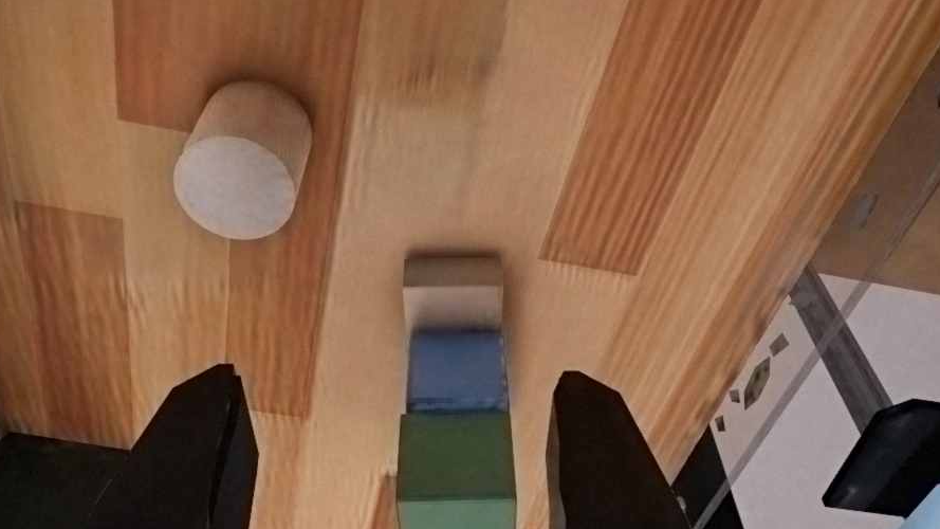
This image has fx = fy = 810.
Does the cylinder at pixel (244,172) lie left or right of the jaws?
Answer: That's left.
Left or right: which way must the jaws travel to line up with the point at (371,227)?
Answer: The point at (371,227)? left.
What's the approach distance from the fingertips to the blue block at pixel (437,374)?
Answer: 2.4 in ahead.
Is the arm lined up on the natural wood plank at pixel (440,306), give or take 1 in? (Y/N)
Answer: N.
